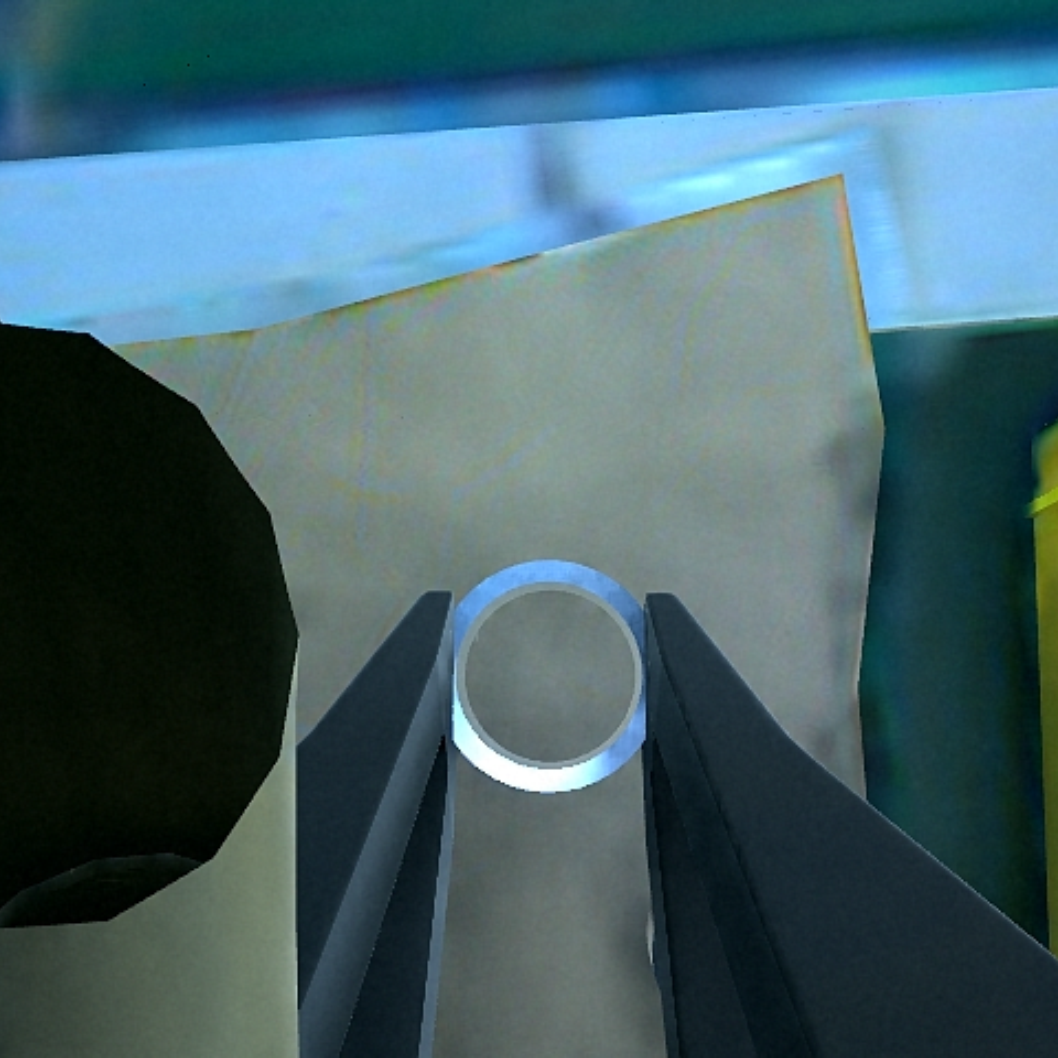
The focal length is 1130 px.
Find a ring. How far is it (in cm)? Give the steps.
Pixel: (508, 580)
Endpoints: (549, 559), (549, 791)
Size in pixels = 791 − 559 = 232 px
Real size ≈ 2.4 cm
Depth = focal length × real size / size in pixels = 1130 × 2.4 / 232 = 11.7 cm
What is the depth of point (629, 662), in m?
0.16
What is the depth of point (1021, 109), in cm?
17.9
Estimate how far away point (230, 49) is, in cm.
19.5
